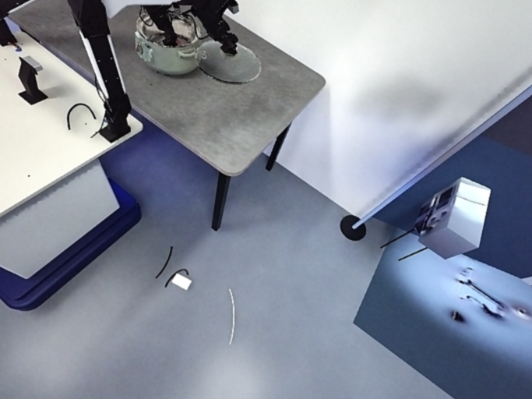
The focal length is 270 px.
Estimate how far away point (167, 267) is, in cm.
149.2
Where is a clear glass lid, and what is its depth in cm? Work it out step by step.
Location: (246, 67)
Opposite edges: (194, 58), (260, 67)
Apparent size = √((260 − 194)² + (67 − 58)²) = 67 px
True size ≈ 23.2 cm
Depth = focal length × true size / apparent size = 270 × 23.2 / 67 = 93.5 cm
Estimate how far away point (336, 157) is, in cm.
164.6
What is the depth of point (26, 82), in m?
0.871
